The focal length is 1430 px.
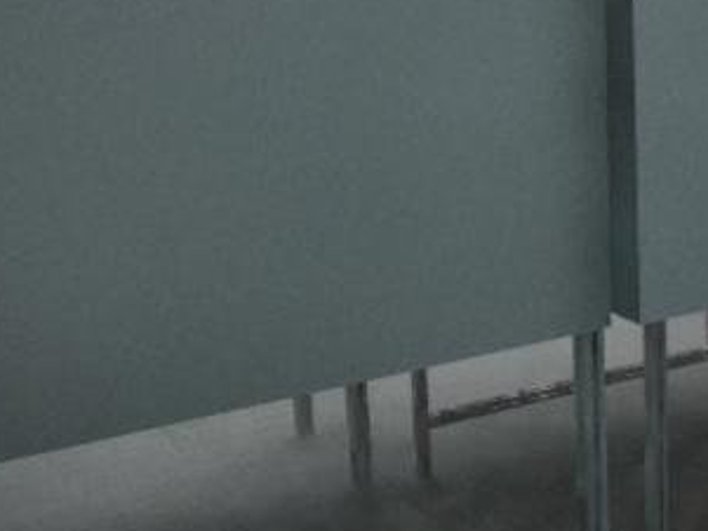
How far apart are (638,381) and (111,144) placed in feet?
7.817

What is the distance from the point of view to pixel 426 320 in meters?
2.220

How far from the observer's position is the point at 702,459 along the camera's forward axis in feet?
11.378

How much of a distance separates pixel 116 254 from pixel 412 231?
1.477 ft

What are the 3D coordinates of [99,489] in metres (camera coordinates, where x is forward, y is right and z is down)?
(3.573, -0.611, 0.542)

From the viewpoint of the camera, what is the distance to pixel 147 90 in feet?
6.433

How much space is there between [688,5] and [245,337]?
2.888ft

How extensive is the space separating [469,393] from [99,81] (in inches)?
88.99

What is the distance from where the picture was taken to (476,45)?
7.039 ft

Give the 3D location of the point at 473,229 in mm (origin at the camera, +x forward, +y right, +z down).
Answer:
(2217, 186, -57)

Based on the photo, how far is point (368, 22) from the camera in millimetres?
2066

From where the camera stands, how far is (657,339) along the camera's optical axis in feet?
7.947

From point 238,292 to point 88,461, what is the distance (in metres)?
1.799

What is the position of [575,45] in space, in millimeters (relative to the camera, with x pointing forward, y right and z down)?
(2215, 347, -346)

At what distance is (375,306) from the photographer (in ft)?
7.144

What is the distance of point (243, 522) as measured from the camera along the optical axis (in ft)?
10.943

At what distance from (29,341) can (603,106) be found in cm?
94.9

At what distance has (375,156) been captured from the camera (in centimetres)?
212.0
